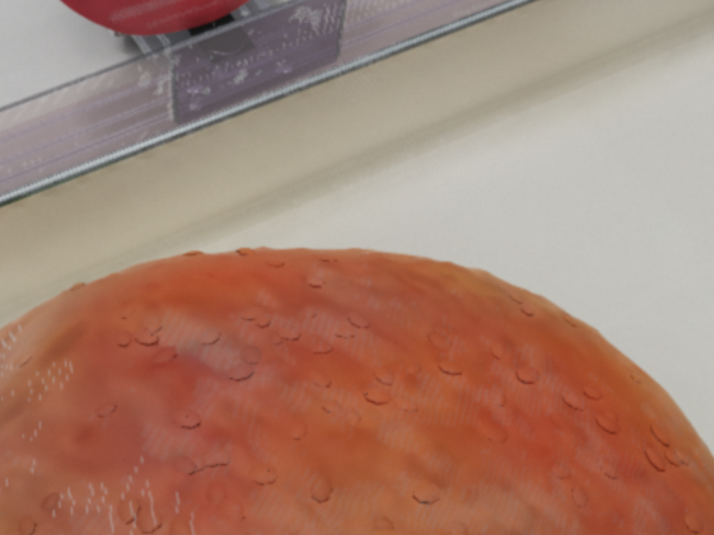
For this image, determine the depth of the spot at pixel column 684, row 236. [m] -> 0.243 m.
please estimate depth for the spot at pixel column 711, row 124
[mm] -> 262 mm.
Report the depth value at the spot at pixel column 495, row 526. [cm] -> 9.5 cm.
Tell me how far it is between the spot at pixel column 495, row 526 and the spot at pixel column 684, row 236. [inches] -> 6.4 in.
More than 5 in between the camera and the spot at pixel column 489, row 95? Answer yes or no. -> Yes.
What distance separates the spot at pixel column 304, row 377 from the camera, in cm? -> 10.2 cm.
